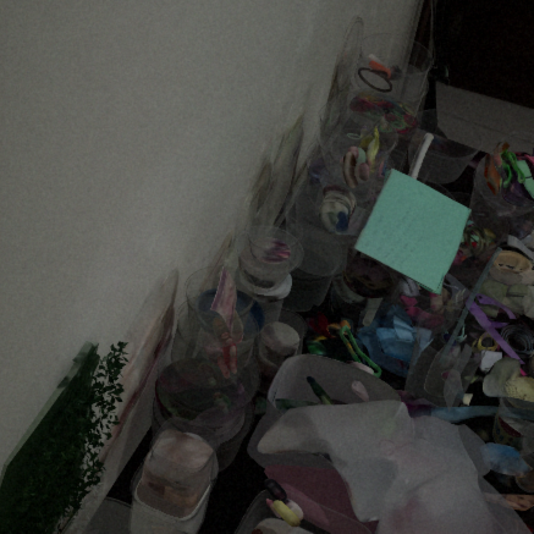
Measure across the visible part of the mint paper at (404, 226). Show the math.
True size ≈ 15.4 cm
Edge pixels: (370, 212), (458, 249)
Size in the image = √((458 - 370)² + (249 - 212)²) = 95 px
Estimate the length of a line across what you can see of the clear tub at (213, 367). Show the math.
True size ≈ 10.8 cm
Edge pixels: (173, 340), (249, 353)
Size in the image = √((249 - 173)² + (353 - 340)²) = 77 px
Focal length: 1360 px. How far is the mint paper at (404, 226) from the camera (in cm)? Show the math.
Depth = focal length × true size / size in the image = 1360 × 15.4 / 95 = 220.5 cm
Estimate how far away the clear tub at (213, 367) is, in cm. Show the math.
Depth = focal length × true size / size in the image = 1360 × 10.8 / 77 = 190.8 cm
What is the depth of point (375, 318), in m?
2.255
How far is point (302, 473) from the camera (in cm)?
193.7
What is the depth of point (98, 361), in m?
1.690
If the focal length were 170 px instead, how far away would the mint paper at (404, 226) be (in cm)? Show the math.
Depth = focal length × true size / size in the image = 170 × 15.4 / 95 = 27.6 cm
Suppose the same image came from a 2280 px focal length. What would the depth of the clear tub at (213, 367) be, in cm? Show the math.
Depth = focal length × true size / size in the image = 2280 × 10.8 / 77 = 319.8 cm
